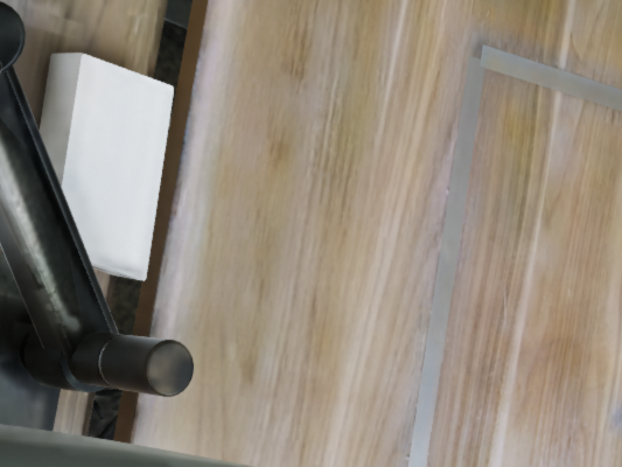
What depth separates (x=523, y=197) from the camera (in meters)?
1.493

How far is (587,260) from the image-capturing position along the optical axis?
1535 mm

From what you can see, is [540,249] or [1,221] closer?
[1,221]

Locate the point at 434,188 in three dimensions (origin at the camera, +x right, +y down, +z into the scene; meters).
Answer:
(0.098, -0.036, 1.439)

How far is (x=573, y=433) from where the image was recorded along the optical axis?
152.8cm

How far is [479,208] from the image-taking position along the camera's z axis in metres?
1.466

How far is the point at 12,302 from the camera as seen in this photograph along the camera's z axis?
126.5cm

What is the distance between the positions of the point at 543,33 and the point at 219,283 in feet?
1.231

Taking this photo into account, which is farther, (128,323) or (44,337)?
(128,323)

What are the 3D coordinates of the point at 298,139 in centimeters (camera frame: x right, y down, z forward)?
(-1.0, -7.1, 136.3)

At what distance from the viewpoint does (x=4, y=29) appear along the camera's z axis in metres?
1.066

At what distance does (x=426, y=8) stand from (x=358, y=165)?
0.464ft

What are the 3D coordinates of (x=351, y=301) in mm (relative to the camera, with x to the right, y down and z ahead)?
(31, 53, 1393)

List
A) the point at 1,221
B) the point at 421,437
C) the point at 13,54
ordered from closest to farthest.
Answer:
the point at 13,54
the point at 1,221
the point at 421,437

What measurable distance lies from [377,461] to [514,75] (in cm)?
33.7

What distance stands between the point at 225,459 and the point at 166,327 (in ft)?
0.364

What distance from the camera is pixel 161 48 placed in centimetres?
229.8

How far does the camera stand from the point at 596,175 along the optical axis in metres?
1.541

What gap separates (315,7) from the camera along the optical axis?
1371 mm

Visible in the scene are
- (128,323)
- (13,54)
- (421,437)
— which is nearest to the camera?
(13,54)

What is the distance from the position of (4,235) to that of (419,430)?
41.8cm

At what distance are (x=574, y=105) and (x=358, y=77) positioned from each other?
22.7 centimetres

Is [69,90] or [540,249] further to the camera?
[540,249]
